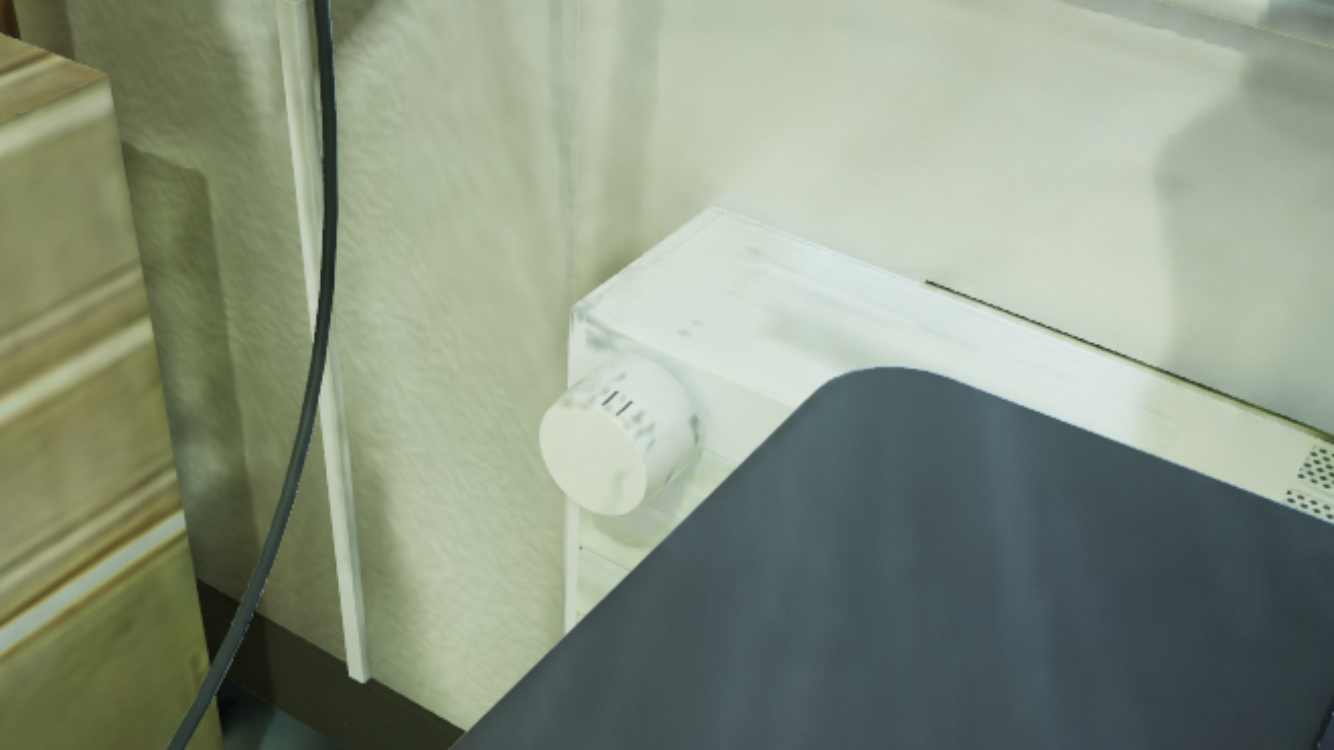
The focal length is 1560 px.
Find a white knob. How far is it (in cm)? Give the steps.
Pixel: (621, 428)
Opposite edges: (561, 488), (679, 381)
Size in pixels = sqrt((679 - 561)**2 + (488 - 381)**2) = 159 px
Physical size ~ 7.1 cm
Depth = focal length * physical size / size in pixels = 1560 * 7.1 / 159 = 69.7 cm
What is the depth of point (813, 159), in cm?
73.3
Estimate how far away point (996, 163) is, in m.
0.681
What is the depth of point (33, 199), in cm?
83.3
